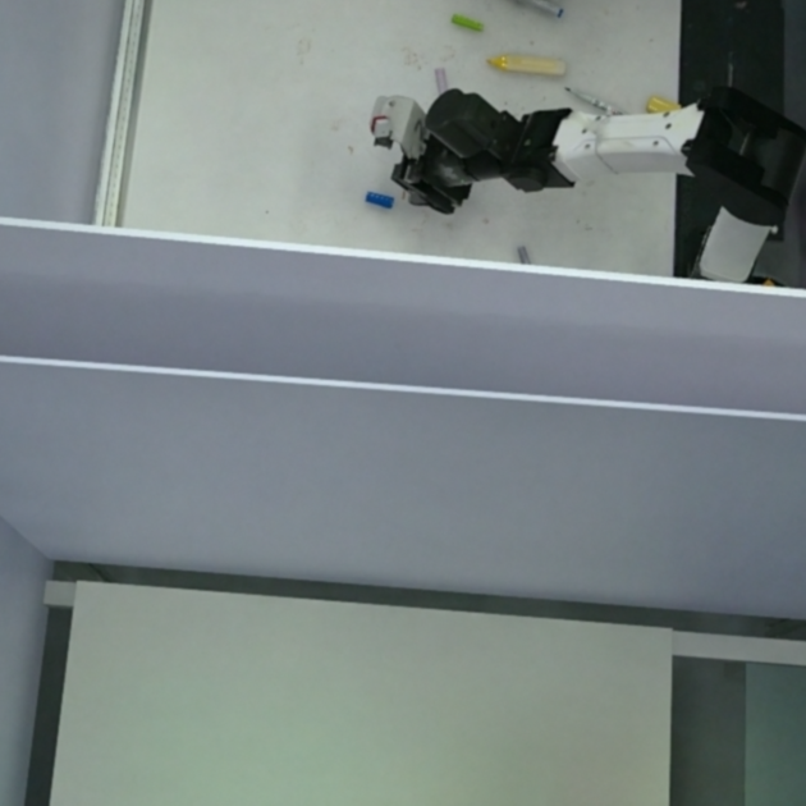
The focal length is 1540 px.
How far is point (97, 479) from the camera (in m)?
1.39
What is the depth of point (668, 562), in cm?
155.1
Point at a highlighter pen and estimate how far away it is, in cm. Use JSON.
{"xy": [541, 64], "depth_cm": 202.9}
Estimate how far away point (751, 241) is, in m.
1.68
